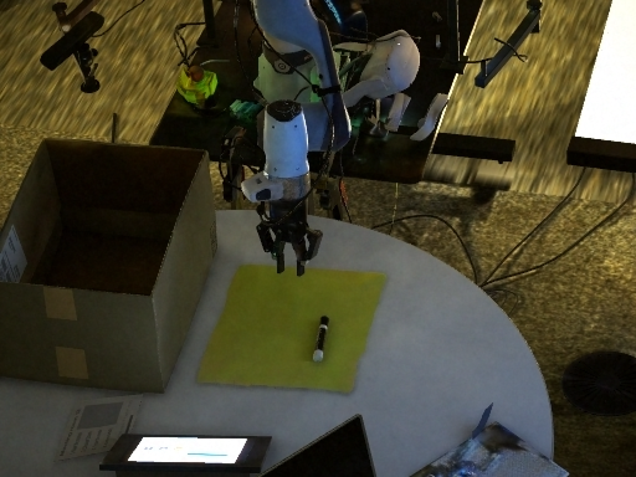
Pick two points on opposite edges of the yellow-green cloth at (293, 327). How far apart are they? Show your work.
True span: about 31.1 cm
Edges: (217, 322), (367, 333)
Span in pixels = sqrt((367 - 217)^2 + (333 - 322)^2) = 150 px
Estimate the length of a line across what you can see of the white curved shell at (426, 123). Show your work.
True span: about 11.2 cm
Edges: (417, 140), (443, 94)
Span in pixels = sqrt((443 - 417)^2 + (140 - 94)^2) = 53 px
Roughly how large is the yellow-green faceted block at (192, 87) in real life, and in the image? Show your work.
True span: about 9.1 cm
Edges: (176, 87), (217, 87)
Span in pixels = 217 - 176 = 41 px
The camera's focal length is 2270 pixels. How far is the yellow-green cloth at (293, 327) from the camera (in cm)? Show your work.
Distance from the camera = focal length * true span / span in pixels = 2270 * 31.1 / 150 = 470.6 cm
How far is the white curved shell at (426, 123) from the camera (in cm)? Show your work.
Distance from the camera = focal length * true span / span in pixels = 2270 * 11.2 / 53 = 479.7 cm
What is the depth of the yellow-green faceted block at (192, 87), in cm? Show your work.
Distance from the camera = focal length * true span / span in pixels = 2270 * 9.1 / 41 = 503.8 cm
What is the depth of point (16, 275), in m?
4.58
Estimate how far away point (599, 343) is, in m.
5.56
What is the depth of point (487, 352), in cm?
452.4
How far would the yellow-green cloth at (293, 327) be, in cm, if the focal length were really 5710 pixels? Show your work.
Distance from the camera = focal length * true span / span in pixels = 5710 * 31.1 / 150 = 1183.9 cm
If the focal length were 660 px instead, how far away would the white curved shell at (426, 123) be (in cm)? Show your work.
Distance from the camera = focal length * true span / span in pixels = 660 * 11.2 / 53 = 139.5 cm
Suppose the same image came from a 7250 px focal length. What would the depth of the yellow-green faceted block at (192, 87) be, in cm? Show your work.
Distance from the camera = focal length * true span / span in pixels = 7250 * 9.1 / 41 = 1609.1 cm
